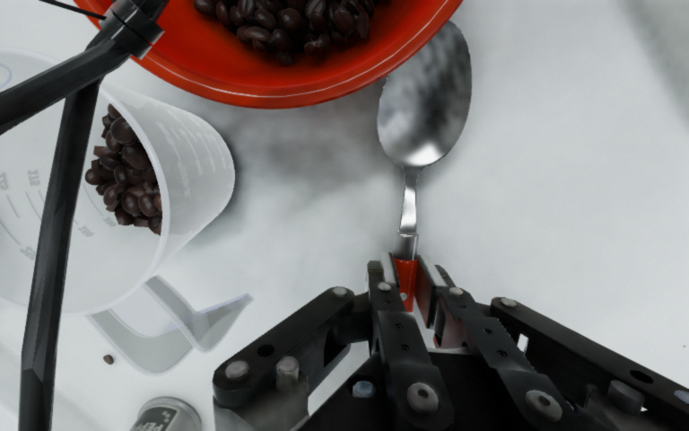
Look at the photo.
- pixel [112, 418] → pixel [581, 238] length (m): 0.34
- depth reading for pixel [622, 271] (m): 0.18
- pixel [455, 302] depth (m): 0.12
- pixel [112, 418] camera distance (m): 0.22
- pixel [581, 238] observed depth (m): 0.18
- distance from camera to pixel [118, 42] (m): 0.06
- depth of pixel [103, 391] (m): 0.21
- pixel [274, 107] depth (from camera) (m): 0.11
